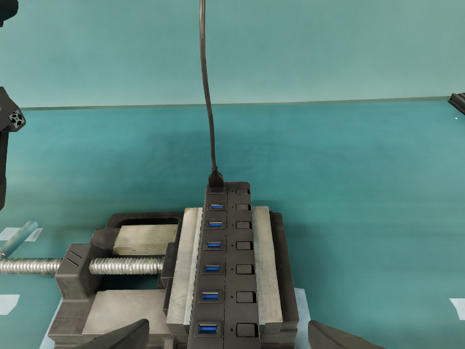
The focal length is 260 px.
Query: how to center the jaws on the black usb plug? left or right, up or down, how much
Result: Left 1.4 cm, then up 5.7 cm
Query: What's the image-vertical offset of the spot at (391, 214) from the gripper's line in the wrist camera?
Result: Up 1.5 cm
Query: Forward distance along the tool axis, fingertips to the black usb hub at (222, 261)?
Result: ~8.0 cm
